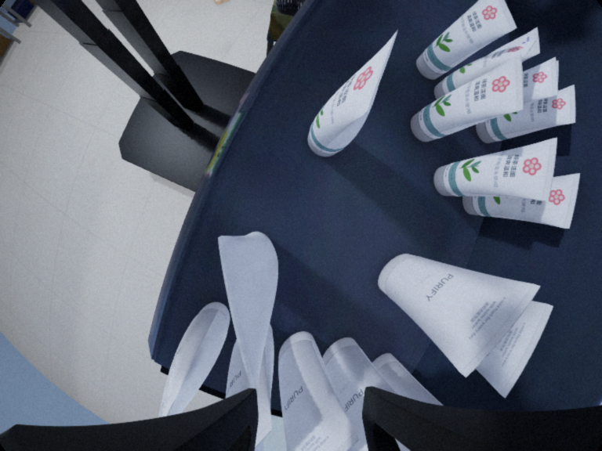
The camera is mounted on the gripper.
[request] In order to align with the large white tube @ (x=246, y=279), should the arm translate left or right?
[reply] left
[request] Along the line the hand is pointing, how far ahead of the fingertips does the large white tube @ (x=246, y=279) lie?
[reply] 39 millimetres
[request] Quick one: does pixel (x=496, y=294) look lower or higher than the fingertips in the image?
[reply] higher
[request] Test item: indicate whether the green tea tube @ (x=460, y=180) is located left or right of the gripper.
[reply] right
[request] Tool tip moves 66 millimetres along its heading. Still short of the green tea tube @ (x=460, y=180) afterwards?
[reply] yes
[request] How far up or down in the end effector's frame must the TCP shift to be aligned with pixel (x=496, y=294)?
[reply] 19 millimetres up
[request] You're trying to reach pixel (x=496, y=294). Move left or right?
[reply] right
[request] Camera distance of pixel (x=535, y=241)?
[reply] 190 millimetres
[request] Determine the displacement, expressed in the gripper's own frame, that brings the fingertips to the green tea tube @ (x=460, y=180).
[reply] 157 millimetres right, 117 millimetres up, 140 millimetres forward
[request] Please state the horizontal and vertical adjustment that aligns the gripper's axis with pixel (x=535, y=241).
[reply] 244 millimetres right, 52 millimetres up
